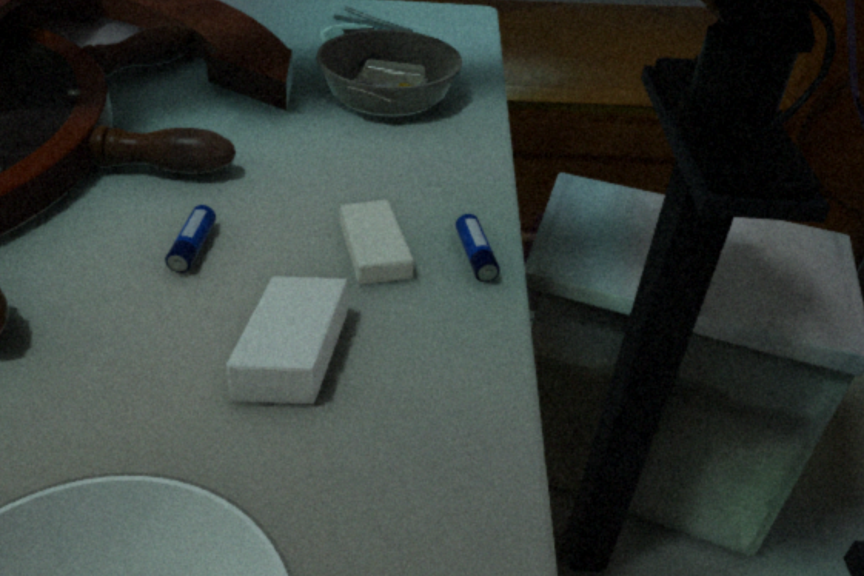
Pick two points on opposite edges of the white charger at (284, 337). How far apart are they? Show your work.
Real size ≈ 4.4 cm
Opposite edges: (248, 325), (332, 355)
Apparent size = √((332 − 248)² + (355 − 325)²) = 89 px
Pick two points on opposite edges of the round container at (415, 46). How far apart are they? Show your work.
Real size ≈ 9.8 cm
Opposite edges: (323, 73), (457, 73)
Apparent size = 457 − 323 = 134 px
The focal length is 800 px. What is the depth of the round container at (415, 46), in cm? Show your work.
Distance from the camera = focal length × real size / apparent size = 800 × 9.8 / 134 = 58.5 cm
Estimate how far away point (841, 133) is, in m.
1.059
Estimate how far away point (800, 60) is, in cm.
106.9
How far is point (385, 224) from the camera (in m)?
0.462
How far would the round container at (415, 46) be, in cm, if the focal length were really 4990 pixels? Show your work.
Distance from the camera = focal length × real size / apparent size = 4990 × 9.8 / 134 = 364.9 cm
